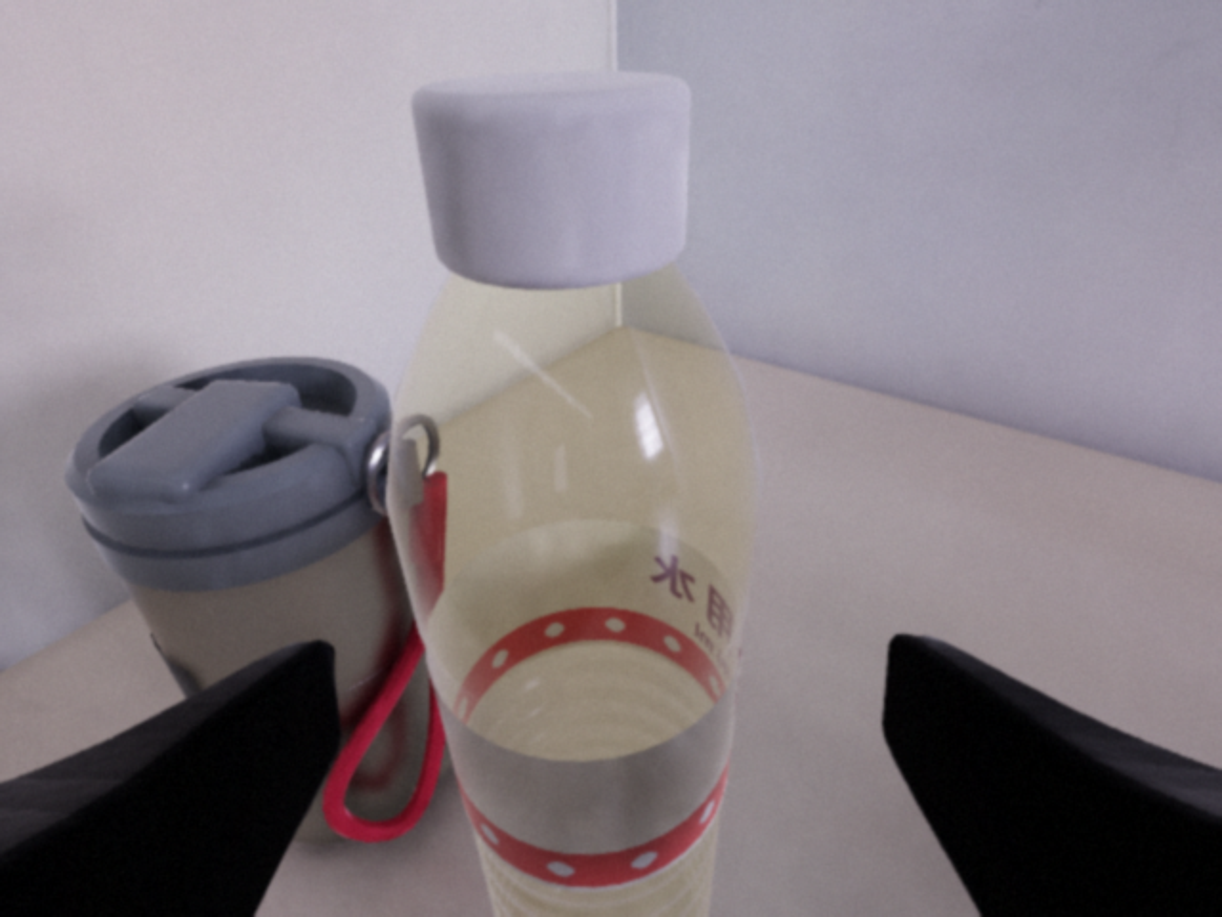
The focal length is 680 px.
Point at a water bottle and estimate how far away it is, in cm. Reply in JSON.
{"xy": [548, 394], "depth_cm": 7.5}
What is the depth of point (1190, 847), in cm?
6.1
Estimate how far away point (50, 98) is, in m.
0.247
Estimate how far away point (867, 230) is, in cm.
43.1
